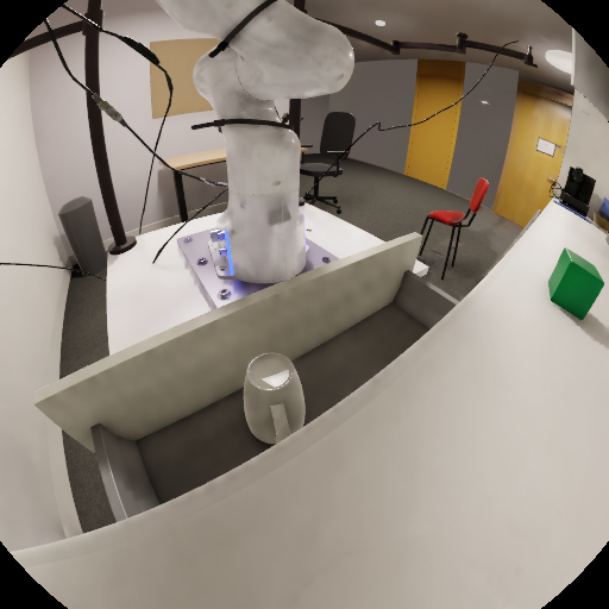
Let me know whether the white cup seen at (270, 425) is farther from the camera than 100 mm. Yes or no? yes
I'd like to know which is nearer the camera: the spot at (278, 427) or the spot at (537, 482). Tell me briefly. The spot at (537, 482) is closer to the camera.
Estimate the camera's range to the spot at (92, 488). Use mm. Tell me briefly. 641 mm or so.
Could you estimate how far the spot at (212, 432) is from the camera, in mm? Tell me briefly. Roughly 286 mm.
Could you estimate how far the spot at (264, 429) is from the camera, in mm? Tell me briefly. About 256 mm.
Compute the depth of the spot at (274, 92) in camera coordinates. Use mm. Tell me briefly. Somewhere near 255 mm.
